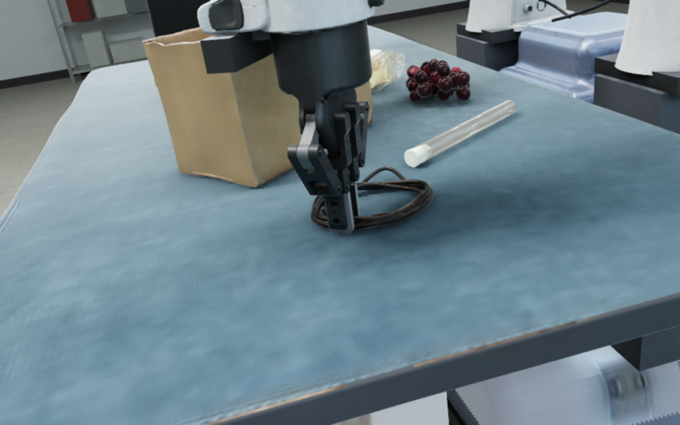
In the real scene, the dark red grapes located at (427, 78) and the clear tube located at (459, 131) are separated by 19.5 cm, point to point.
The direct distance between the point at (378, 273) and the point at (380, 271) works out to 0.4 cm.
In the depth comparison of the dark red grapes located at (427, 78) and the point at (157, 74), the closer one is the point at (157, 74).
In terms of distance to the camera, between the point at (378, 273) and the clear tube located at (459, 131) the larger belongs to the clear tube located at (459, 131).
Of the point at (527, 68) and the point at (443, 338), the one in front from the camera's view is the point at (443, 338).
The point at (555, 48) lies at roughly 108.6 cm from the camera.
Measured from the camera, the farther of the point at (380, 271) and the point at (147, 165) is the point at (147, 165).
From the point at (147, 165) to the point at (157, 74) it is 14.0 cm.
